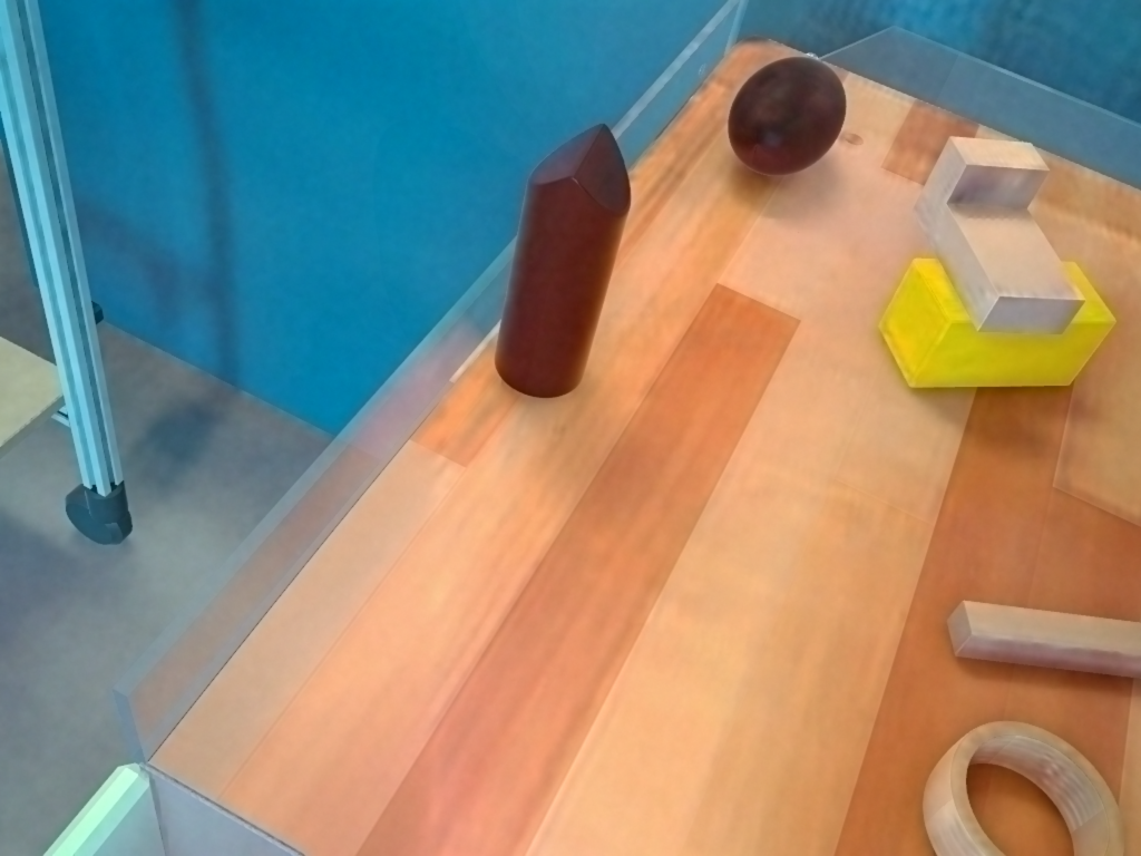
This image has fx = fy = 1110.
width of the dark brown egg:
47 millimeters
estimated width of the dark reddish-brown post:
26 millimeters
